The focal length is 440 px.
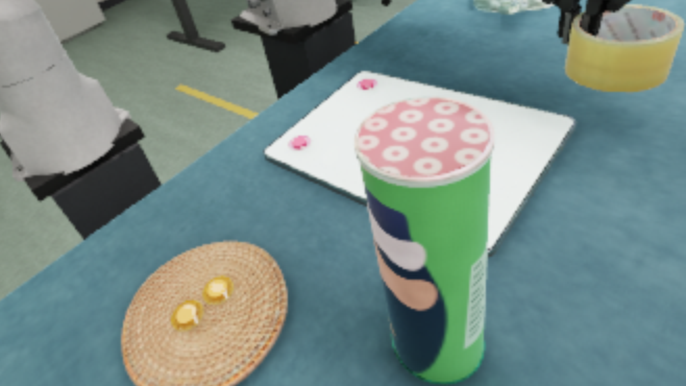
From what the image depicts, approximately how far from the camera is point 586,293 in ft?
1.269

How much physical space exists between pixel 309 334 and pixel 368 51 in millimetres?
505

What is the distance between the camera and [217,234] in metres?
0.481

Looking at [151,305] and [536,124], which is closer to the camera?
[151,305]

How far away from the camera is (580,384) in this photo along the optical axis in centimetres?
34.1

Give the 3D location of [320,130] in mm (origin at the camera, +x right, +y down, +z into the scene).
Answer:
(-36, -86, 576)

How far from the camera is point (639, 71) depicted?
1.449ft

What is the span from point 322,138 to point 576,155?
282mm

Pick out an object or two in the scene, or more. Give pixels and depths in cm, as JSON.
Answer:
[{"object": "green chips can", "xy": [426, 314], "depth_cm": 28.8}, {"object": "brown woven round coaster", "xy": [213, 359], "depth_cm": 37.3}, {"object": "yellow tape roll", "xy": [611, 59], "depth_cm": 44.0}]

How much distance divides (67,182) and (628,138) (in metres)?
0.702

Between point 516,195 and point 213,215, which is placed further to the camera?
point 213,215

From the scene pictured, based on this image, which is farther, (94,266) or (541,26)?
(541,26)

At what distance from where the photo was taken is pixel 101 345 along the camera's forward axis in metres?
0.403

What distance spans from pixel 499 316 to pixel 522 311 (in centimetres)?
1.8

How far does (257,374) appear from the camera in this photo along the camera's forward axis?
0.369 metres

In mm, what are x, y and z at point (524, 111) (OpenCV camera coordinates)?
(210, -101, 544)

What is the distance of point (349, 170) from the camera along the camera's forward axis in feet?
1.684

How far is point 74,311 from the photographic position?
17.01 inches
